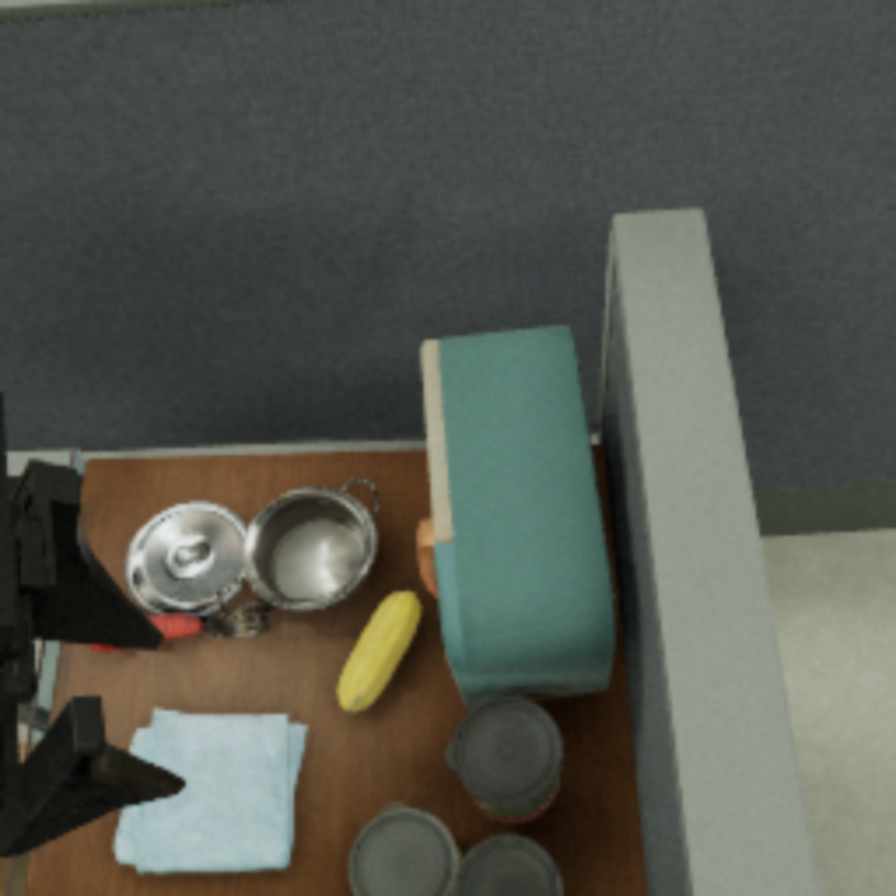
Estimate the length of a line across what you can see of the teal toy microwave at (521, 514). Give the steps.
Real span ~ 11.4 cm
Opposite edges: (417, 529), (601, 504)
Span in pixels = sqrt((601 - 417)**2 + (529 - 504)**2) = 186 px
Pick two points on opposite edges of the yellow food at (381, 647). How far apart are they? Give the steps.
Real span ~ 8.9 cm
Opposite edges: (350, 710), (409, 592)
Span in pixels = sqrt((409 - 350)**2 + (710 - 592)**2) = 132 px
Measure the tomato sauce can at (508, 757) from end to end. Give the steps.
Real span ~ 7.6 cm
Opposite edges: (466, 714), (552, 801)
Span in pixels = sqrt((552 - 466)**2 + (801 - 714)**2) = 122 px
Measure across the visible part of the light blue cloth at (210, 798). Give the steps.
Real span ~ 10.0 cm
Opposite edges: (206, 870), (215, 714)
Span in pixels = sqrt((215 - 206)**2 + (870 - 714)**2) = 156 px
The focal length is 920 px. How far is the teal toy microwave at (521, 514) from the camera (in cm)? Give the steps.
Depth = focal length * real span / span in pixels = 920 * 11.4 / 186 = 56.4 cm
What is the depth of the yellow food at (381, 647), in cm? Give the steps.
Depth = focal length * real span / span in pixels = 920 * 8.9 / 132 = 62.0 cm
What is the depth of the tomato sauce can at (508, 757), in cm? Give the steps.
Depth = focal length * real span / span in pixels = 920 * 7.6 / 122 = 57.3 cm
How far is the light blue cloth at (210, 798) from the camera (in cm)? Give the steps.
Depth = focal length * real span / span in pixels = 920 * 10.0 / 156 = 59.0 cm
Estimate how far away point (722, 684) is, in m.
0.41
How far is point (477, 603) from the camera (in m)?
0.50
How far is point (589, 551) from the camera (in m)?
0.51
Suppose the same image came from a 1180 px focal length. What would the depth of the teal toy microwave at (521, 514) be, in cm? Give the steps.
Depth = focal length * real span / span in pixels = 1180 * 11.4 / 186 = 72.3 cm
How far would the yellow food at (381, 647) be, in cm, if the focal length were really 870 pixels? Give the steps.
Depth = focal length * real span / span in pixels = 870 * 8.9 / 132 = 58.7 cm
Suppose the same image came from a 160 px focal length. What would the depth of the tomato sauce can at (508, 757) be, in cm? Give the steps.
Depth = focal length * real span / span in pixels = 160 * 7.6 / 122 = 10.0 cm
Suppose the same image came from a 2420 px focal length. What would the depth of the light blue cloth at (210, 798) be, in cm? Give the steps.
Depth = focal length * real span / span in pixels = 2420 * 10.0 / 156 = 155.1 cm
